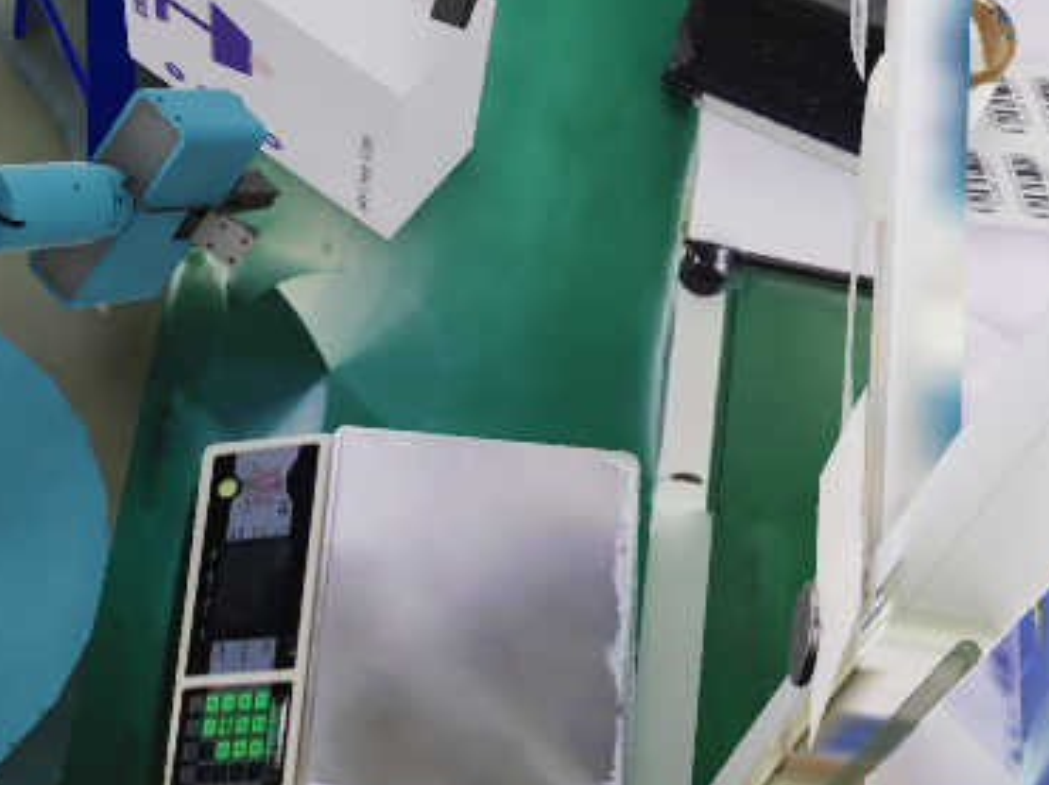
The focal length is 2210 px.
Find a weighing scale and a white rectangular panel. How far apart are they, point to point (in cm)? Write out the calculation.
Weighing scale: at (449, 542), depth ≈ 152.0 cm
White rectangular panel: at (766, 188), depth ≈ 179.1 cm
Offset in the image plane ≈ 36.7 cm
Depth offset = 179.1 − 152.0 = 27.1 cm
Total distance = √(offset in the image plane² + depth offset²) = √(36.7² + 27.1²) = 45.6 cm
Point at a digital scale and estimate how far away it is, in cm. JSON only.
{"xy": [262, 545], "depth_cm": 155.6}
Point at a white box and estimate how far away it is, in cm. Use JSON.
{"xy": [352, 4], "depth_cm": 160.1}
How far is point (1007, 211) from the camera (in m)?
1.131
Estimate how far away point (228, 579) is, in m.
1.556
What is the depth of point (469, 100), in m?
1.710
